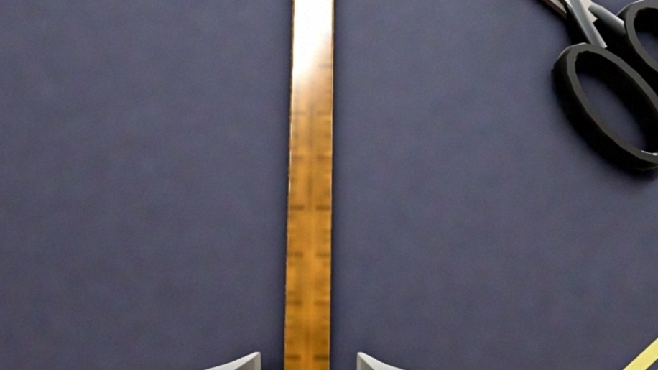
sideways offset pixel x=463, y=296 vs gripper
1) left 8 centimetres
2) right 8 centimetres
2)
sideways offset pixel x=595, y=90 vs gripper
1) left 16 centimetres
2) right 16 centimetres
2)
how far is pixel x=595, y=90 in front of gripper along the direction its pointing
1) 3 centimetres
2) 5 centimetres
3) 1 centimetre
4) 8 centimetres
2)
